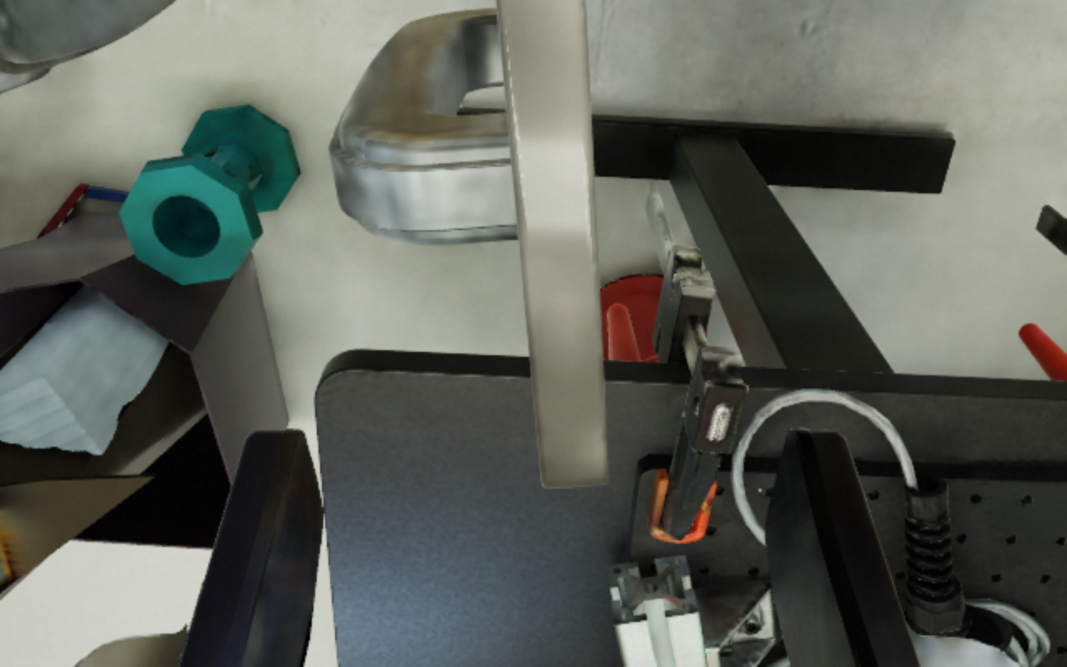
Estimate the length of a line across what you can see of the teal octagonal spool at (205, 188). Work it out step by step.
Real span ≈ 11.5 cm
Opposite edges: (158, 159), (261, 224)
Span in pixels = √((261 - 158)² + (224 - 159)²) = 122 px
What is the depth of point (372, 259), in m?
1.167
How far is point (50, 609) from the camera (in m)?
1.452
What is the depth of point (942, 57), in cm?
105.2
